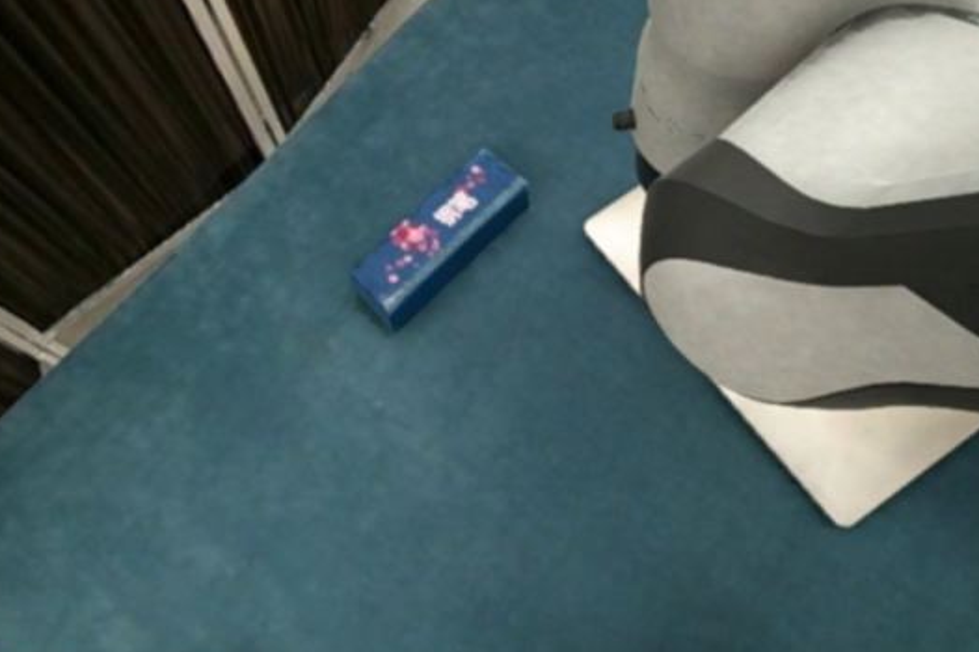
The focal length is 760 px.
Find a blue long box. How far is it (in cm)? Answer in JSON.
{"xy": [432, 259], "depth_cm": 60.8}
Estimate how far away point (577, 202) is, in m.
0.654
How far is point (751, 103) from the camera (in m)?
0.311
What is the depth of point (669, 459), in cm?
57.8
